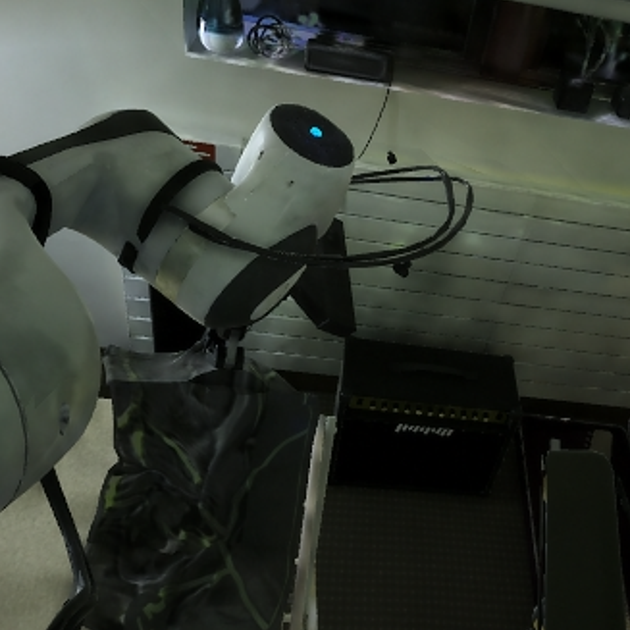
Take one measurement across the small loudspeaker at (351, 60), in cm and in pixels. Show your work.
Actual size ≈ 20.7 cm
Opposite edges: (304, 53), (394, 68)
Size in the image = sqrt((394 - 304)^2 + (68 - 53)^2) = 91 px
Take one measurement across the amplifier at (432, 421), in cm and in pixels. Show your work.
Actual size ≈ 48.9 cm
Opposite edges: (333, 409), (514, 431)
Size in the image = sqrt((514 - 333)^2 + (431 - 409)^2) = 182 px
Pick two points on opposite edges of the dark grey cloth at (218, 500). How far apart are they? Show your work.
Actual size ≈ 20.6 cm
Opposite edges: (100, 489), (302, 508)
Size in the image = sqrt((302 - 100)^2 + (508 - 489)^2) = 203 px
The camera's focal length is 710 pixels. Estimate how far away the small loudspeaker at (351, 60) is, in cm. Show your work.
Depth = focal length * actual size / size in the image = 710 * 20.7 / 91 = 161.5 cm
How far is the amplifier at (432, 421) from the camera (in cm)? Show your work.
Depth = focal length * actual size / size in the image = 710 * 48.9 / 182 = 190.8 cm
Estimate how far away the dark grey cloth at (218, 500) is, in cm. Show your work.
Depth = focal length * actual size / size in the image = 710 * 20.6 / 203 = 72.0 cm
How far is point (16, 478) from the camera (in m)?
0.277
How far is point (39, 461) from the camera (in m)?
0.289
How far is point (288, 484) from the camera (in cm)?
77.0
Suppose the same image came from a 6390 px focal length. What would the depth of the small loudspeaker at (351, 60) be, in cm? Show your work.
Depth = focal length * actual size / size in the image = 6390 * 20.7 / 91 = 1453.5 cm
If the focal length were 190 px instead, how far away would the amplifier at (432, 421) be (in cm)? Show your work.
Depth = focal length * actual size / size in the image = 190 * 48.9 / 182 = 51.0 cm
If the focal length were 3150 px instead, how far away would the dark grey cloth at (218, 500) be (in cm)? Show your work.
Depth = focal length * actual size / size in the image = 3150 * 20.6 / 203 = 319.7 cm
